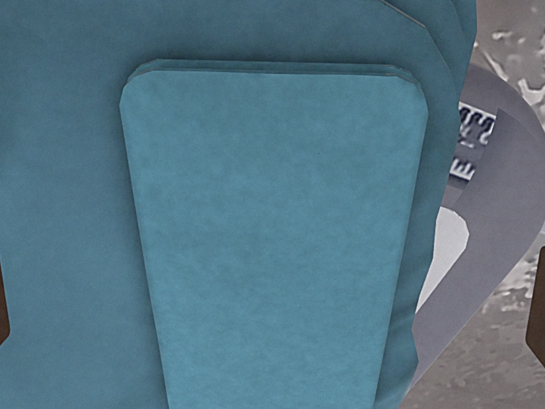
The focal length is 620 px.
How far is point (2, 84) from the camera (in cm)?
12.1
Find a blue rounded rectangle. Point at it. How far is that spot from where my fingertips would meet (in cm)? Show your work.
Where the fingertips would meet: at (269, 290), depth ≈ 8.6 cm
Blue rounded rectangle: at (232, 248), depth ≈ 13.5 cm
Ahead = object depth - fingertip depth = 13.5 - 8.6 = 4.9 cm
Right of the fingertips ≈ -1.0 cm
Down from the fingertips ≈ -0.6 cm
Straight-line distance = √(ahead² + right² + down²) = √(4.9² + (-1.0)² + (-0.6)²) = 5.0 cm
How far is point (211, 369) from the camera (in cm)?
16.1
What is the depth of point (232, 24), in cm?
11.7
